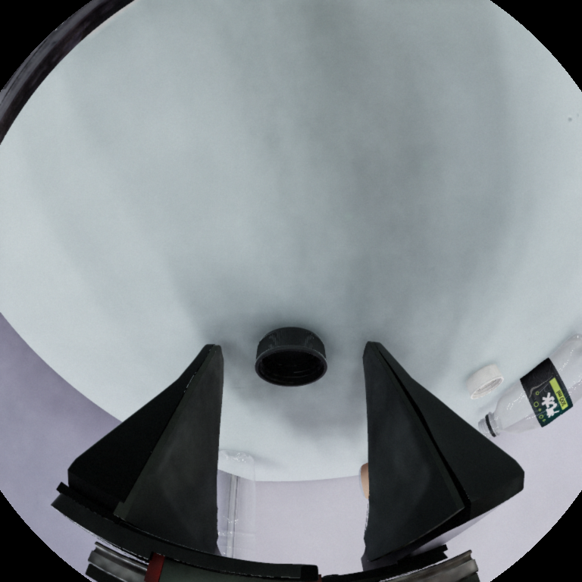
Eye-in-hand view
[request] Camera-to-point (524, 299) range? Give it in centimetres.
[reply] 9.2 cm
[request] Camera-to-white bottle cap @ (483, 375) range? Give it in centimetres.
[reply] 12.8 cm
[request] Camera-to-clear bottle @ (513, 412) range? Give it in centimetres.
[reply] 14.7 cm
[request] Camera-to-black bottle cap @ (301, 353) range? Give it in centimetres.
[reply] 10.8 cm
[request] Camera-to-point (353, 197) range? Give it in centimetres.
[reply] 6.5 cm
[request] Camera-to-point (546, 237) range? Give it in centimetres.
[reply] 6.7 cm
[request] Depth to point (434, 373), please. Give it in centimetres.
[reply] 13.1 cm
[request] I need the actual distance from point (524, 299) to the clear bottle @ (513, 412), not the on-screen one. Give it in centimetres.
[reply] 15.8 cm
